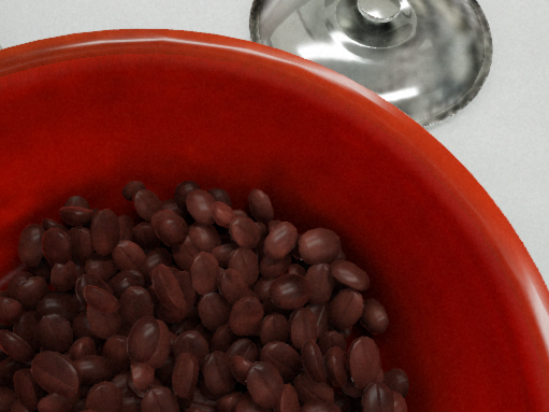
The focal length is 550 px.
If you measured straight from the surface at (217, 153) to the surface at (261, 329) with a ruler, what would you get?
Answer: 4.7 centimeters
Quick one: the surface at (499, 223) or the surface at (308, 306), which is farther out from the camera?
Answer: the surface at (308, 306)
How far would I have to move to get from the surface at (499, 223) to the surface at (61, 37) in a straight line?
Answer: 10.3 centimeters
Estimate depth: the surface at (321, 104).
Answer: 12.3 centimeters
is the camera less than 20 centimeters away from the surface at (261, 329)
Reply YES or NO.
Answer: YES
